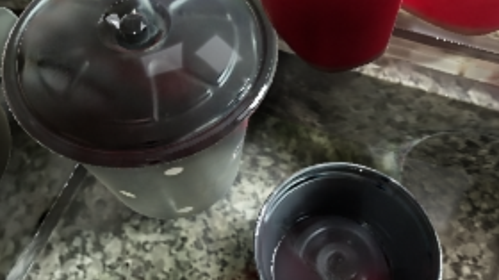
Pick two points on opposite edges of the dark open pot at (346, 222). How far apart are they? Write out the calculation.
True span ≈ 13.8 cm
Edges: (253, 253), (441, 253)
Span in the image = 441 - 253 = 188 px
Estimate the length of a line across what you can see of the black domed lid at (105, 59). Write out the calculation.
True span ≈ 18.5 cm
Edges: (2, 59), (277, 59)
Span in the image = 277 - 2 = 275 px
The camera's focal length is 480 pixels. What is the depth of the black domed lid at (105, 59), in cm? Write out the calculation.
Depth = focal length · true span / span in the image = 480 · 18.5 / 275 = 32.3 cm
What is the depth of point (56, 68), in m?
0.30
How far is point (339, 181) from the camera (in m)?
0.39
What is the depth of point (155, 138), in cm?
29.2
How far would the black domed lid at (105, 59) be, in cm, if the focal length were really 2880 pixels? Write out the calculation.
Depth = focal length · true span / span in the image = 2880 · 18.5 / 275 = 193.7 cm
